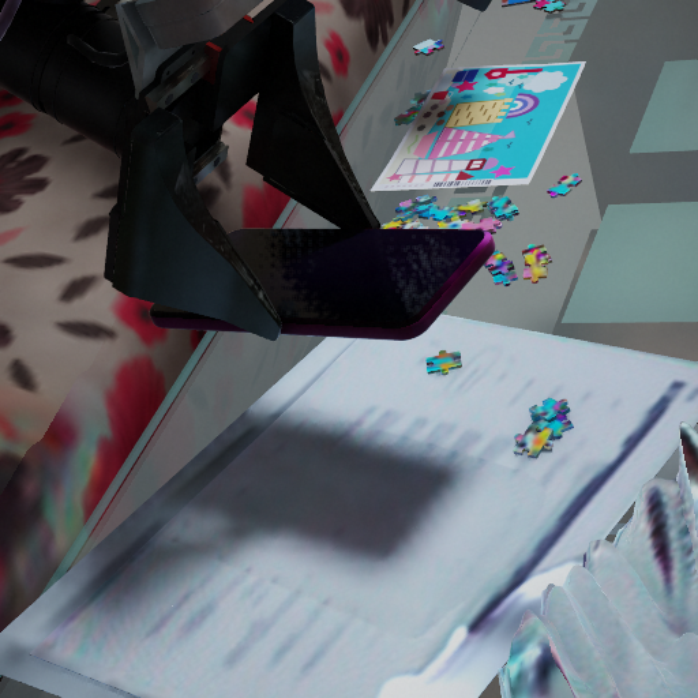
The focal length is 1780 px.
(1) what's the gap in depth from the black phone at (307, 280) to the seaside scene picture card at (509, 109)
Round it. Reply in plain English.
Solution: The difference in camera distance, the seaside scene picture card at (509, 109) minus the black phone at (307, 280), is 32 centimetres.
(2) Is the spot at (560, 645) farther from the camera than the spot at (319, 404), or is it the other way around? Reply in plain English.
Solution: Measured from the camera, the farther of the spot at (560, 645) and the spot at (319, 404) is the spot at (319, 404).
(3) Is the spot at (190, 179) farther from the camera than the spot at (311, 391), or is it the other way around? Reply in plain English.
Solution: Checking the spot at (190, 179) against the spot at (311, 391), the farther from the camera turns out to be the spot at (311, 391).
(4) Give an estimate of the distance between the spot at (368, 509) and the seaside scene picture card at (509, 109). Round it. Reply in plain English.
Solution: The distance separating the spot at (368, 509) and the seaside scene picture card at (509, 109) is roughly 40 centimetres.
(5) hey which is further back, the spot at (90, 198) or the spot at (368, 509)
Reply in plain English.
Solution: In terms of distance to the camera, between the spot at (90, 198) and the spot at (368, 509) the larger belongs to the spot at (90, 198).
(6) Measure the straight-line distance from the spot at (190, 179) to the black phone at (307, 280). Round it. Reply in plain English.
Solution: A straight line from the spot at (190, 179) to the black phone at (307, 280) would be 9 centimetres long.
